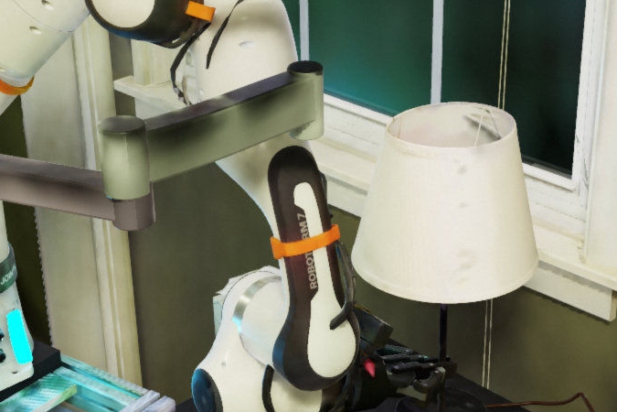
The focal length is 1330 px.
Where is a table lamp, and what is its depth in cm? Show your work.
Pixel: (473, 208)
Opposite edges: (372, 285), (518, 142)
Size in the image = sqrt((518 - 372)^2 + (285 - 142)^2) = 204 px
Physical size: about 23.7 cm
Distance = focal length * physical size / size in the image = 1330 * 23.7 / 204 = 154.5 cm
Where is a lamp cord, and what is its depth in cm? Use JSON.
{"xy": [529, 403], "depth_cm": 174.5}
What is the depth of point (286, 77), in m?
1.221
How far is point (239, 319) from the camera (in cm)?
145.7
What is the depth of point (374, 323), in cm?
150.8
